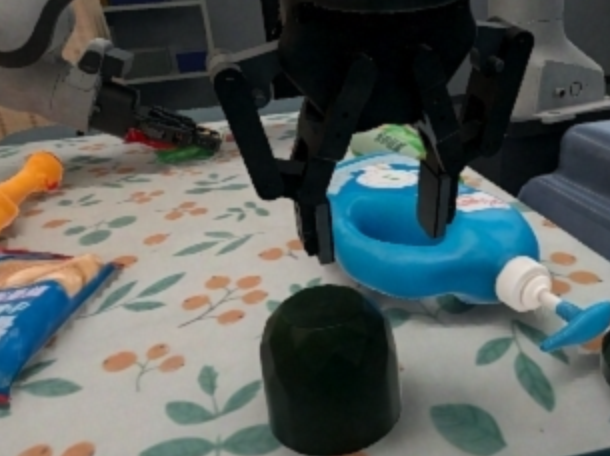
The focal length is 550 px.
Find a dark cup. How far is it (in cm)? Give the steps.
Position in the image: (351, 401)
Endpoints: (319, 286), (341, 455)
Size in the image = sqrt((341 - 319)^2 + (455 - 286)^2) = 170 px
Actual size: about 8.9 cm
Distance from the camera = focal length * actual size / size in the image = 550 * 8.9 / 170 = 28.8 cm
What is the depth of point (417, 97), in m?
0.230
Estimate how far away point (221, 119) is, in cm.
108.0
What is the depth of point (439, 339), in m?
0.368
